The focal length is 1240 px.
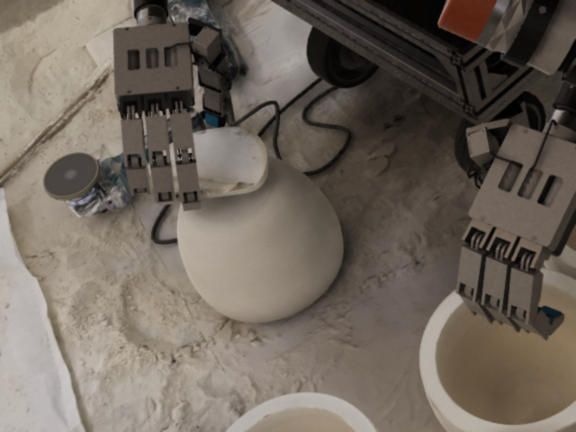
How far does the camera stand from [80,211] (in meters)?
1.922

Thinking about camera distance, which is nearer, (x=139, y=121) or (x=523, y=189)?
(x=523, y=189)

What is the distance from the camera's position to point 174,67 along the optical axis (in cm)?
161.3

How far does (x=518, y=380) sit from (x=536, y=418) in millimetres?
58

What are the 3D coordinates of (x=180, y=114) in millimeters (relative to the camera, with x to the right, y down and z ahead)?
(-137, -129, 1583)

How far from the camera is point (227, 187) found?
5.398 ft

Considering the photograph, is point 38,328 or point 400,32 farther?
point 38,328

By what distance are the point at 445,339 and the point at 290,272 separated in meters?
0.286

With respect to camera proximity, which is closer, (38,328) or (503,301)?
(503,301)

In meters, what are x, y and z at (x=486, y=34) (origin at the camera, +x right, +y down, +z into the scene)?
(0.174, -0.159, 1.090)

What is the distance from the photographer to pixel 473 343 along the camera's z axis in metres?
1.521

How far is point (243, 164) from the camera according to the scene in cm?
166.9

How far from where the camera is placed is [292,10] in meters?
1.780

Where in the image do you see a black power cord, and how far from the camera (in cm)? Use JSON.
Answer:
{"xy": [154, 230], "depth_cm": 191.4}

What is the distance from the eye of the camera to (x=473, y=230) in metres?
1.335

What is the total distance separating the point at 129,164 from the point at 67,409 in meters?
0.373

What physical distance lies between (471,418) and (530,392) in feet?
0.594

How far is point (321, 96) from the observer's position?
200.4cm
